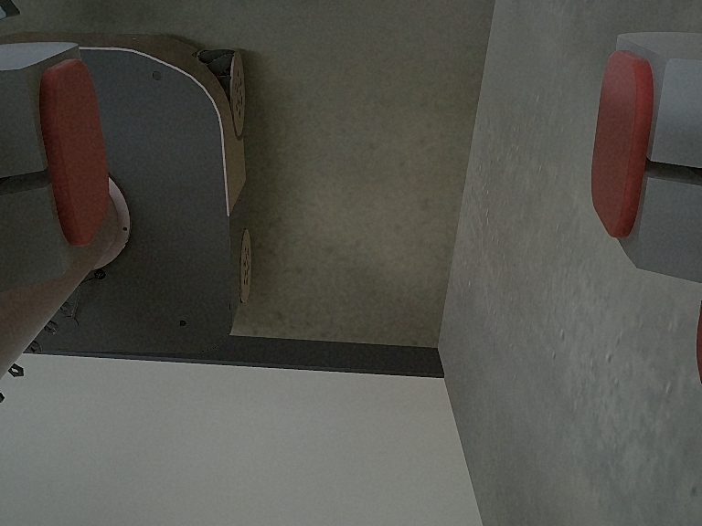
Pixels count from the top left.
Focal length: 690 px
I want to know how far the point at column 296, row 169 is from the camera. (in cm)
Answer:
Approximately 129.2 cm.
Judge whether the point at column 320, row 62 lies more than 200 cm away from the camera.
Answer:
Nope.
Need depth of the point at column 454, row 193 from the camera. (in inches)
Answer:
About 51.7 in from the camera.
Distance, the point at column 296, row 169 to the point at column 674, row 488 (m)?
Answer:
That's roughly 0.919 m.
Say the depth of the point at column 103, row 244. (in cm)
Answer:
It's about 100.0 cm away.
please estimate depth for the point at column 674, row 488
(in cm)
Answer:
Around 51.0 cm.
